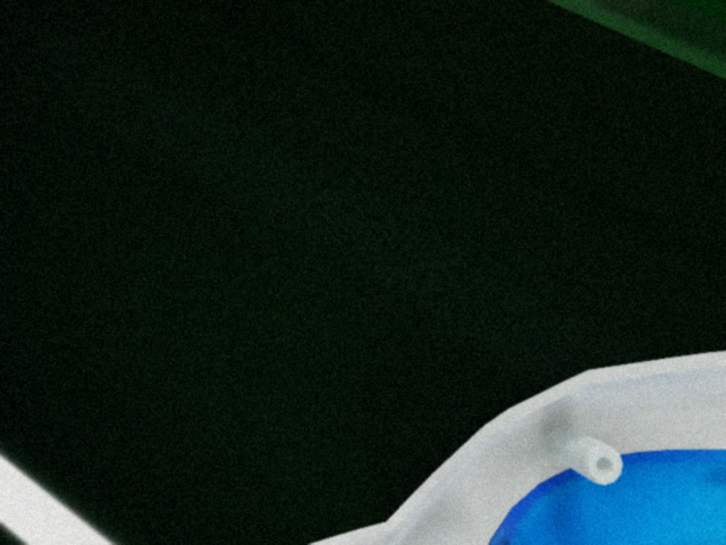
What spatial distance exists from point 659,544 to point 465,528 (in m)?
0.031

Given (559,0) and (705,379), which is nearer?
(705,379)

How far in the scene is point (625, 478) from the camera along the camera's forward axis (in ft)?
0.288

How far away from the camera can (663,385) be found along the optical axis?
8.1 cm

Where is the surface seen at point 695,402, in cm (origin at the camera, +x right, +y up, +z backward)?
(5.2, -2.0, -8.8)

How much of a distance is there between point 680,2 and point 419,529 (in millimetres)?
117

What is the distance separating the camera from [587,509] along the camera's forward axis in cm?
8.7

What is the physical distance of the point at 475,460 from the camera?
0.083 metres

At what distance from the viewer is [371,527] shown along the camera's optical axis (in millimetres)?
75

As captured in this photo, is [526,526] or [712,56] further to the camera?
[712,56]

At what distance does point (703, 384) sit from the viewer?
0.082m

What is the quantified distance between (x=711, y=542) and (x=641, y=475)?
1.5cm

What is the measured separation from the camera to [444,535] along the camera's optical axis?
86mm

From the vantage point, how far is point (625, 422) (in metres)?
0.088

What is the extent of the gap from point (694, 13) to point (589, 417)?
90 millimetres

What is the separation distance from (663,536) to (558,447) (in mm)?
24

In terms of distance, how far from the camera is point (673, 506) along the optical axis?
0.088 metres

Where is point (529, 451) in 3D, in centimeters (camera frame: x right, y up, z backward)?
(2.6, -2.8, -8.8)

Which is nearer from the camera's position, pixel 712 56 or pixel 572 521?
pixel 572 521

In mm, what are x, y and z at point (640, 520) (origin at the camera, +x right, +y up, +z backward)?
(43, -39, -88)
